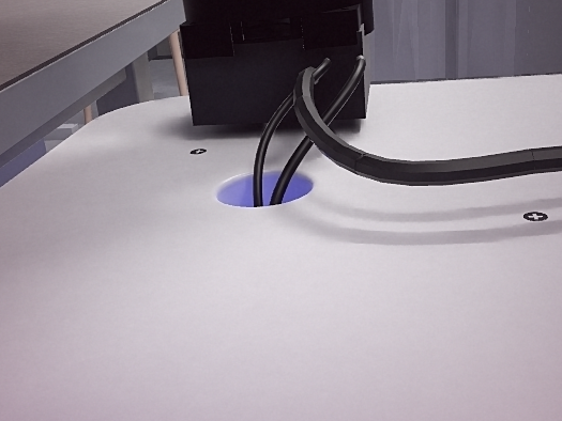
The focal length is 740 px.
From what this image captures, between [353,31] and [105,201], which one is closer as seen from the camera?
[105,201]

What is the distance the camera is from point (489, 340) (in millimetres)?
118

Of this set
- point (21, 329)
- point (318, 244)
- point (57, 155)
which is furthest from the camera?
point (57, 155)

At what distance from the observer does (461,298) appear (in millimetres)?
131

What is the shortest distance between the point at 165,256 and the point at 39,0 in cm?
46.9

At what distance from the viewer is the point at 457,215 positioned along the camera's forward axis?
0.16m

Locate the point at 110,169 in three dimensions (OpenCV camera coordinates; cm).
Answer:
(-5.0, -1.2, 21.8)

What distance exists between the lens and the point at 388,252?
150mm

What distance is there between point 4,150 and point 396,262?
19.8cm

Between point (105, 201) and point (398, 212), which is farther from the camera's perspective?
point (105, 201)

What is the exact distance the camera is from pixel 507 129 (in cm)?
21.7

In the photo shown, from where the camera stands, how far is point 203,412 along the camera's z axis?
10.8 cm

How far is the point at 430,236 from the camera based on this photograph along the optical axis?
0.15 metres

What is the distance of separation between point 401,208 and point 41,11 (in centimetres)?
40.5

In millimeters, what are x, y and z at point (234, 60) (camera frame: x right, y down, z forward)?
(-14, -45, 224)

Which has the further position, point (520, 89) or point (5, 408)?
point (520, 89)

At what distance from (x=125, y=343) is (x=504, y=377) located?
0.206ft

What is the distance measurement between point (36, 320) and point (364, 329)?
61 millimetres

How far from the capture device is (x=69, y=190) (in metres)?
0.20

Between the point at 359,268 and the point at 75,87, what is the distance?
0.25 metres

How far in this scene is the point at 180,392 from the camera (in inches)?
4.47

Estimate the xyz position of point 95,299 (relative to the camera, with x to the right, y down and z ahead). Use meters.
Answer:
(-0.036, 0.017, 0.144)

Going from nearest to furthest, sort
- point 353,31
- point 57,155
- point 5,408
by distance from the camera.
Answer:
point 5,408
point 353,31
point 57,155
